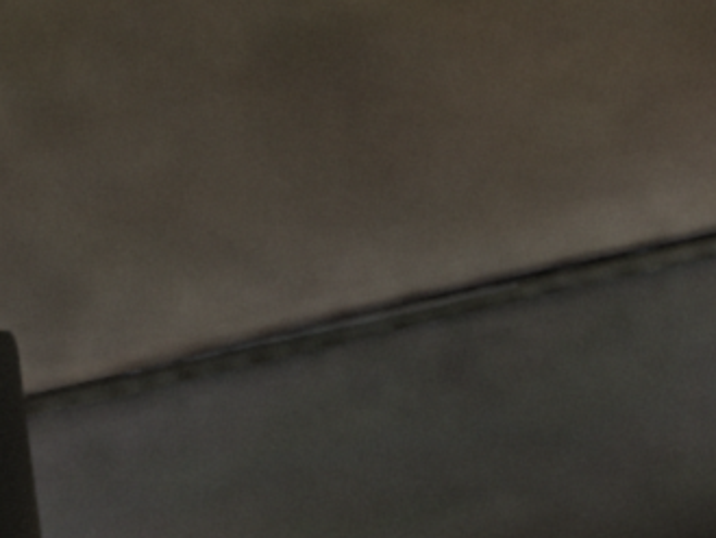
Measure how far the point at (249, 406) and the point at (225, 190) are from each other. Report lengths in cm. Digits only.
Answer:
7.5
How far from the point at (634, 534) is the point at (138, 443)? Report lengths in cm. Digits only.
Answer:
15.4
What's the camera depth reading for the point at (349, 508)? Report lengths in cm. Digits only.
Answer:
47.8
How far does the camera sit from the point at (645, 225)? Report lengths in cm. Digits only.
Answer:
43.3
